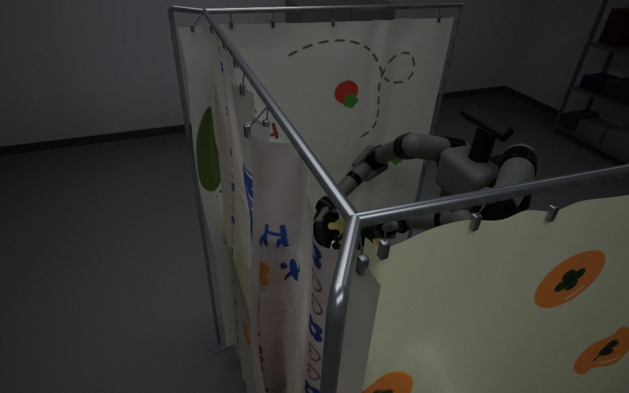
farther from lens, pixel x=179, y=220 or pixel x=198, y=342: pixel x=179, y=220
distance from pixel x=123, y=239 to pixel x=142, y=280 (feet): 1.4
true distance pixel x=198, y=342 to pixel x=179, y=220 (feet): 3.5
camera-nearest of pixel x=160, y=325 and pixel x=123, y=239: pixel x=160, y=325
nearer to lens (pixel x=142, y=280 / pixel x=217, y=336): pixel x=217, y=336
